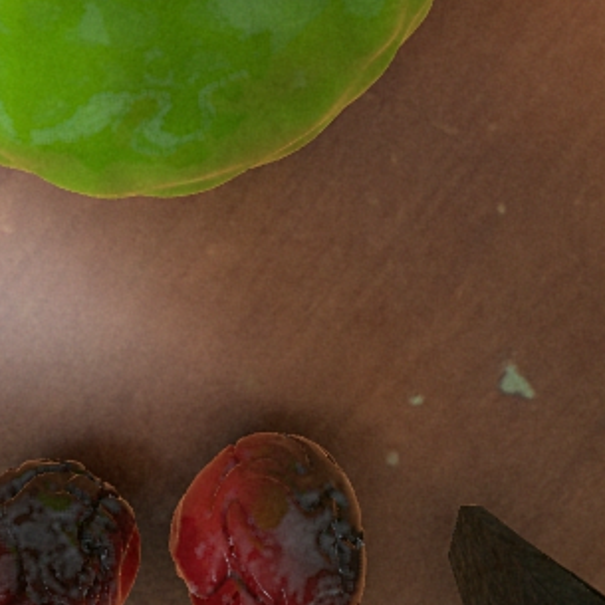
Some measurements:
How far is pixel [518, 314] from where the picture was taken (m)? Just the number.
0.121

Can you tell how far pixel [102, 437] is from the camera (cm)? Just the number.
10.5

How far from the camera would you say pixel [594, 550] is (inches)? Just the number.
5.3

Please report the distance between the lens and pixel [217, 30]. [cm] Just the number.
3.8

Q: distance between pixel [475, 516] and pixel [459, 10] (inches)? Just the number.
3.4

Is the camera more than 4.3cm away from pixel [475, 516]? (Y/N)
Y

